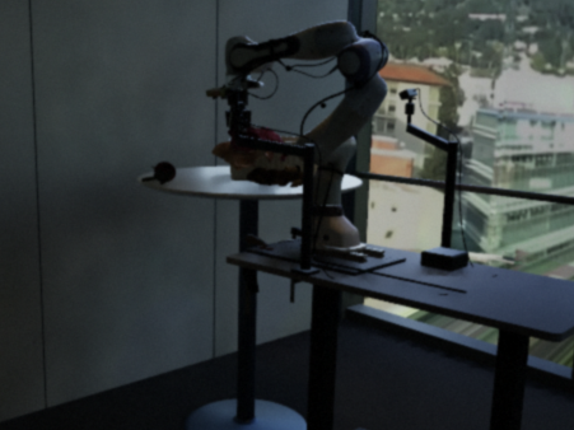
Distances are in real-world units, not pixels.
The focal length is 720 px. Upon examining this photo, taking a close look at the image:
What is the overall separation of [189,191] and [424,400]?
168.6 cm

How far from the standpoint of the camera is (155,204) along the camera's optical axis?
344.9 centimetres

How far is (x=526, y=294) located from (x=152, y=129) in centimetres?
194.1

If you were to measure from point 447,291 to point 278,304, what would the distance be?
2167mm

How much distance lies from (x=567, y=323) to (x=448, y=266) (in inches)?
20.73

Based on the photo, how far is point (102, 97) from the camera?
3159mm

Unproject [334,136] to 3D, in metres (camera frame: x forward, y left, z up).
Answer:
(2.359, -0.151, 0.254)

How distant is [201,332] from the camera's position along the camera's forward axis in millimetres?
3781

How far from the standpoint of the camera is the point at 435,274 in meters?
2.296

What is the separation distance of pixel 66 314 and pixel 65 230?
389 mm

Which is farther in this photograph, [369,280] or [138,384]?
[138,384]

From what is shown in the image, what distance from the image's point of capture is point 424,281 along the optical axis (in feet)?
7.195

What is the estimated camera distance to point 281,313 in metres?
4.205

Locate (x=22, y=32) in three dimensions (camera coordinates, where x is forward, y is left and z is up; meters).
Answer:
(2.856, 1.072, 0.740)

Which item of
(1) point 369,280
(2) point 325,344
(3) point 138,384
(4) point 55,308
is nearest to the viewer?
(1) point 369,280

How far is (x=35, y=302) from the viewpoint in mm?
3063

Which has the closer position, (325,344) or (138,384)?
(325,344)

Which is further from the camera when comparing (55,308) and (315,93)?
(315,93)

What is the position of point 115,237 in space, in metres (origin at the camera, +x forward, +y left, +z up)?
(3.310, 0.804, -0.104)

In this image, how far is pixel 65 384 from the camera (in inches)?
127.23

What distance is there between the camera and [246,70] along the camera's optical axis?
239.5 centimetres

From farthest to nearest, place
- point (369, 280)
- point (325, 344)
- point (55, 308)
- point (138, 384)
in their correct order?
point (138, 384) → point (55, 308) → point (325, 344) → point (369, 280)

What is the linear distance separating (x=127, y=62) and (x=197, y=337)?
146.7 cm
